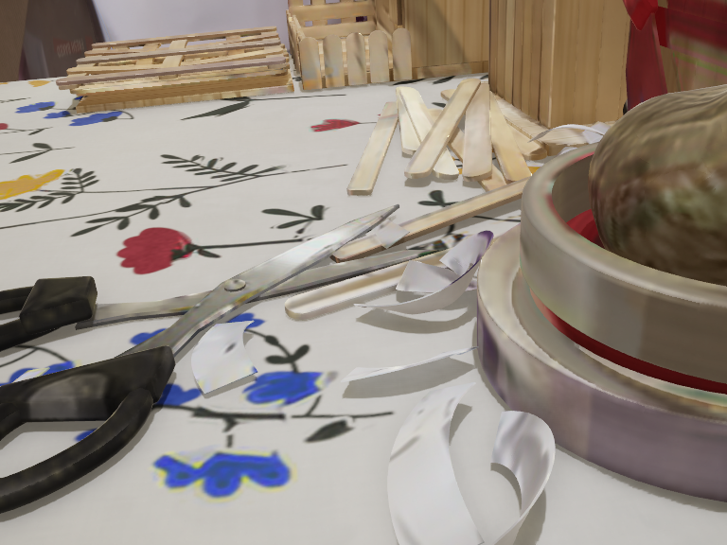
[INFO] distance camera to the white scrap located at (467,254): 0.188 metres
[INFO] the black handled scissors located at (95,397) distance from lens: 0.146 metres
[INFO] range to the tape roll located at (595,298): 0.117 metres
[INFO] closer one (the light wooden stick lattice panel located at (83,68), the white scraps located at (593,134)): the white scraps
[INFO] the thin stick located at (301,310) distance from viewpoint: 0.179 metres
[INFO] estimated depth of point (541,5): 0.275 metres
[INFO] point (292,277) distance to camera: 0.196 metres
